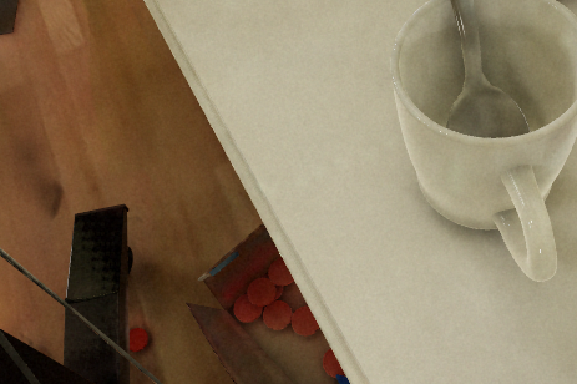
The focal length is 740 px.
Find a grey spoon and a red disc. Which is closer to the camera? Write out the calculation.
Grey spoon: pixel (489, 121), depth ≈ 36.0 cm
Red disc: pixel (279, 316), depth ≈ 82.0 cm
Compare the depths: 36.0 < 82.0
Closer: grey spoon
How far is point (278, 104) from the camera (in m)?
0.429
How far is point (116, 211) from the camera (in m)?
0.997
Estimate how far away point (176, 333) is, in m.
1.022
